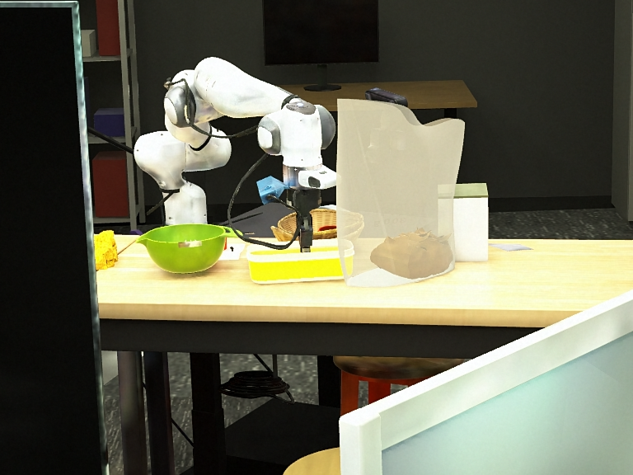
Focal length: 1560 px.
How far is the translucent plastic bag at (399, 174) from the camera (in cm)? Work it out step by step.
Physical size ≈ 39.6 cm
Edge pixels: (398, 285), (401, 104)
Size in the image = √((401 - 398)² + (285 - 104)²) = 181 px
Distance from the camera = focal length · physical size / size in the image = 1560 · 39.6 / 181 = 341.3 cm
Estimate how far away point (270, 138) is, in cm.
346.7
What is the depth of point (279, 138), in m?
3.454
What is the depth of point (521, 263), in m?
3.577
